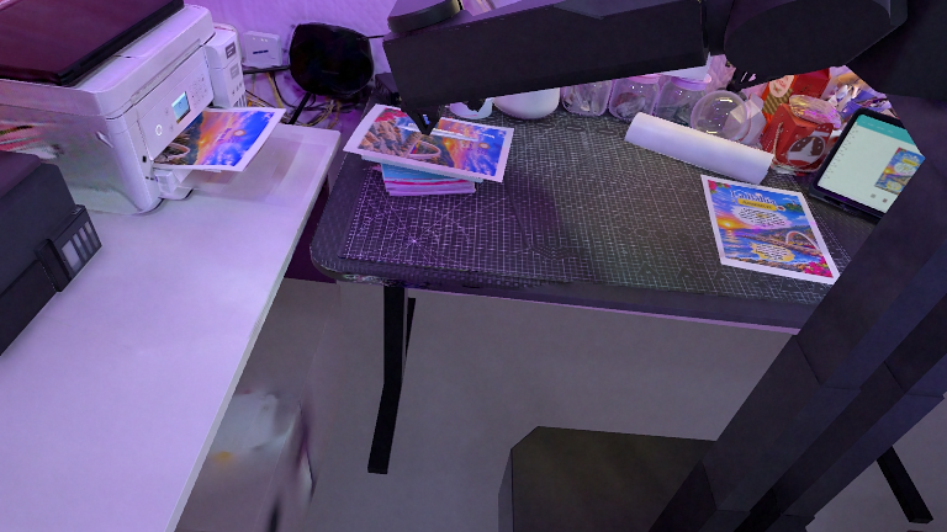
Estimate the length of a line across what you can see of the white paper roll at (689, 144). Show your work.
Physical span ≈ 29.7 cm
Opposite edges: (630, 124), (766, 170)
Span in pixels = √((766 − 630)² + (170 − 124)²) = 144 px
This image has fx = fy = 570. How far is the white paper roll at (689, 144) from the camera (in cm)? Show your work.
Depth = focal length × physical span / span in pixels = 570 × 29.7 / 144 = 117.6 cm
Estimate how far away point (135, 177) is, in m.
0.902
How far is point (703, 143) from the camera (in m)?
1.215
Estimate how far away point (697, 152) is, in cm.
121.8
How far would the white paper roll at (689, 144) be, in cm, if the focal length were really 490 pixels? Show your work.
Depth = focal length × physical span / span in pixels = 490 × 29.7 / 144 = 101.1 cm
